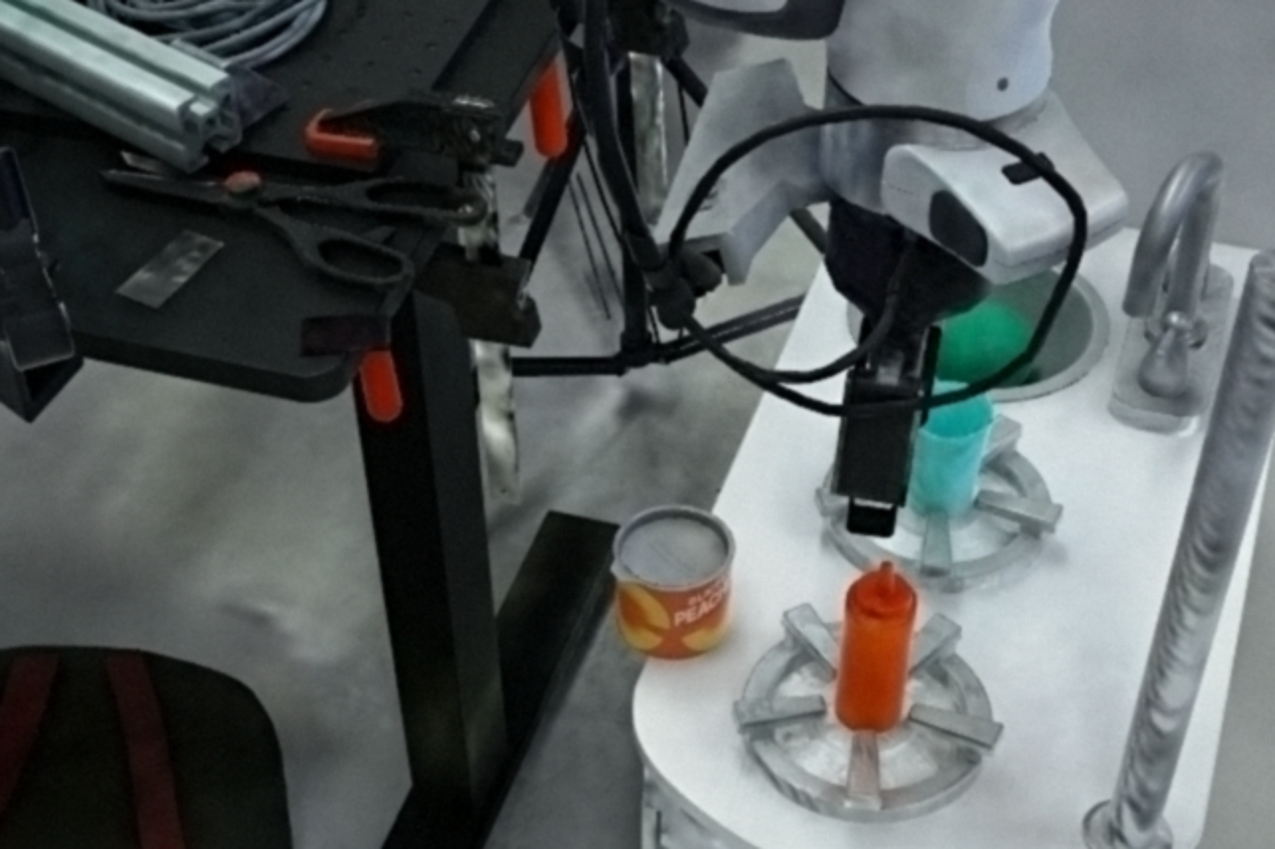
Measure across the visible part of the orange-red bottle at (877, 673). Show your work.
Physical size ≈ 3.6 cm
Endpoints: (837, 669), (908, 677)
Apparent size = √((908 − 837)² + (677 − 669)²) = 71 px
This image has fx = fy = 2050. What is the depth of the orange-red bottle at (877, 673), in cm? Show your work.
Distance from the camera = focal length × physical size ÷ apparent size = 2050 × 3.6 ÷ 71 = 103.9 cm
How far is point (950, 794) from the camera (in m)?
1.04
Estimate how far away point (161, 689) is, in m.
1.63
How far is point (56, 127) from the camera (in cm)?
105.6
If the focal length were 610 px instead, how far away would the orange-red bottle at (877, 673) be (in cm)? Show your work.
Distance from the camera = focal length × physical size ÷ apparent size = 610 × 3.6 ÷ 71 = 30.9 cm
